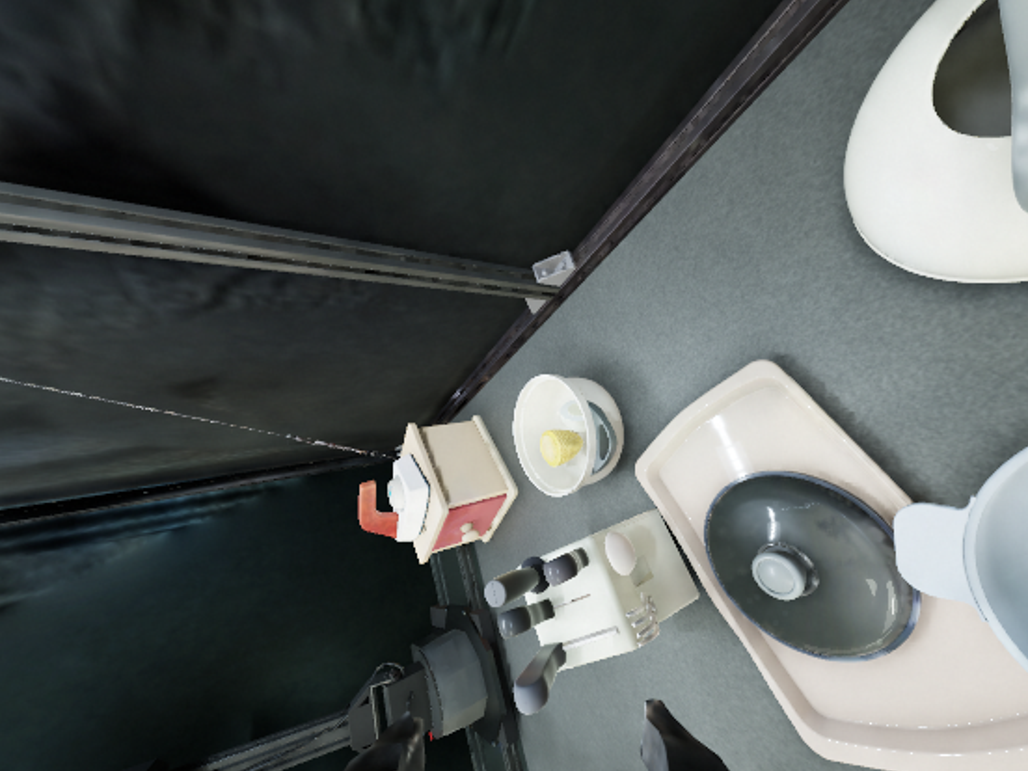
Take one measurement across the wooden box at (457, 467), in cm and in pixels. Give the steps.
True span ≈ 17.1 cm
Edges: (451, 423), (469, 541)
Span in pixels = √((469 - 451)² + (541 - 423)²) = 119 px
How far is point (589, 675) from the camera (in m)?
0.422
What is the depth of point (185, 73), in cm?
16.7
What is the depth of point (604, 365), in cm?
36.0
